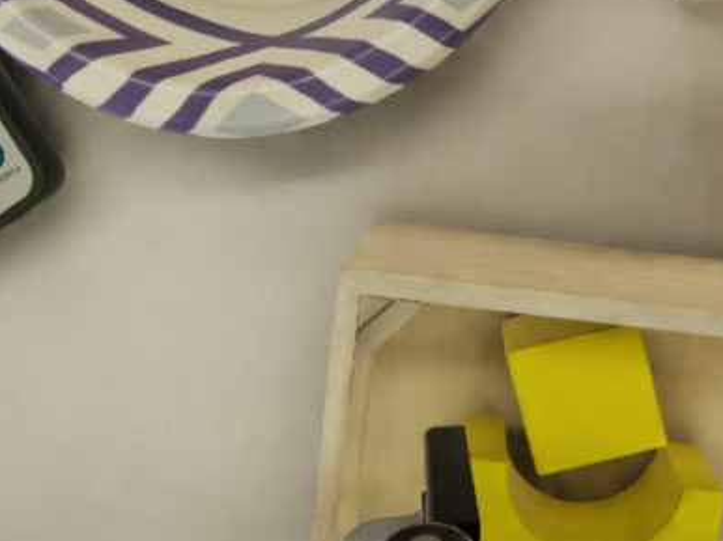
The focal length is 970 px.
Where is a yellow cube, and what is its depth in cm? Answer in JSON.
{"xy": [602, 407], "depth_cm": 21.5}
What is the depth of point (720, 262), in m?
0.238
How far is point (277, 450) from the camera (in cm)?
25.7
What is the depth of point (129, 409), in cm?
25.6
